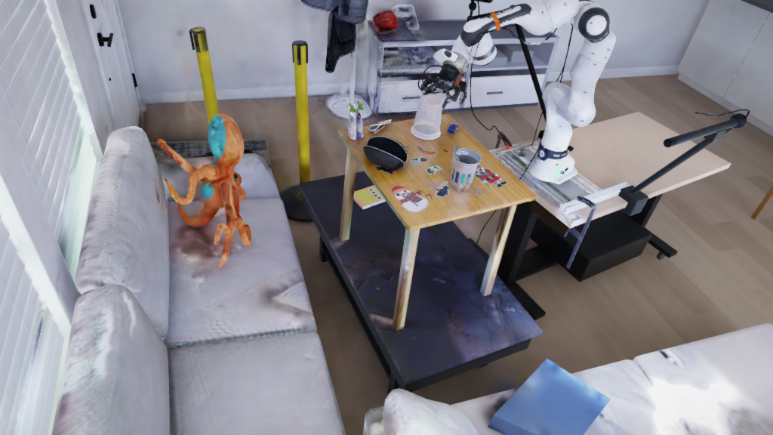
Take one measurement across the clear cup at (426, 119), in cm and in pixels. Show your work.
Actual size ≈ 16.9 cm
Opposite edges: (425, 139), (428, 94)
Size in the image = sqrt((428 - 425)^2 + (139 - 94)^2) = 45 px
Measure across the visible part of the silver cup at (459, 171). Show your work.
Actual size ≈ 14.4 cm
Opposite edges: (453, 189), (469, 149)
Size in the image = sqrt((469 - 453)^2 + (189 - 149)^2) = 43 px
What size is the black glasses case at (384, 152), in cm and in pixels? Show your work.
Actual size ≈ 16.5 cm
Opposite edges: (366, 144), (406, 161)
Size in the image = sqrt((406 - 366)^2 + (161 - 144)^2) = 43 px
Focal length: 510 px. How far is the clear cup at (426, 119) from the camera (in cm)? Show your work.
Distance = focal length * actual size / size in the image = 510 * 16.9 / 45 = 191.5 cm
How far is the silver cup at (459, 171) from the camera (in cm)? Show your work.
Distance = focal length * actual size / size in the image = 510 * 14.4 / 43 = 170.8 cm
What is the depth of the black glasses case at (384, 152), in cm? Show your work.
Distance = focal length * actual size / size in the image = 510 * 16.5 / 43 = 195.7 cm
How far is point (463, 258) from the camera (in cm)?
228.6
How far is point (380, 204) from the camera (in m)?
2.529
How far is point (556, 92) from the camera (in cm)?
205.7
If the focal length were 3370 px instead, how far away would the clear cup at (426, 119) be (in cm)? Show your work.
Distance = focal length * actual size / size in the image = 3370 * 16.9 / 45 = 1265.6 cm
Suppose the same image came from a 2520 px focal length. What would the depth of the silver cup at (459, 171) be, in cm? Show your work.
Distance = focal length * actual size / size in the image = 2520 * 14.4 / 43 = 843.9 cm
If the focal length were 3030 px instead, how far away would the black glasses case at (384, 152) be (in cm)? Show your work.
Distance = focal length * actual size / size in the image = 3030 * 16.5 / 43 = 1162.7 cm
